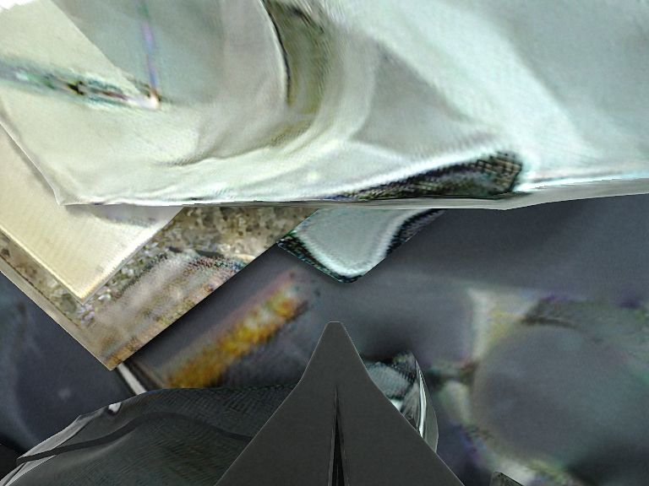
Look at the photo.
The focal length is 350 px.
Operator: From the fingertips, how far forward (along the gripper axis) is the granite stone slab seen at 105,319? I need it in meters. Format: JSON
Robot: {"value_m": 0.035}
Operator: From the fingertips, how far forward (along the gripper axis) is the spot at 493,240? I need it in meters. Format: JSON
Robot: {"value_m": 0.060}
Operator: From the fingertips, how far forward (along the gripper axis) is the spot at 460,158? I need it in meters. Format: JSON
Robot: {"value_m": 0.008}
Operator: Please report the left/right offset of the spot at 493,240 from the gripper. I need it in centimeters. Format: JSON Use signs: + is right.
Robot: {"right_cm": 7.3}
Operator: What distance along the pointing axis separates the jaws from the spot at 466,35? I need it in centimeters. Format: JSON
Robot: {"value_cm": 1.2}
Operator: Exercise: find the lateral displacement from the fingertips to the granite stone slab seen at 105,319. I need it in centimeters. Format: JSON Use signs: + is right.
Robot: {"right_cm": -10.0}
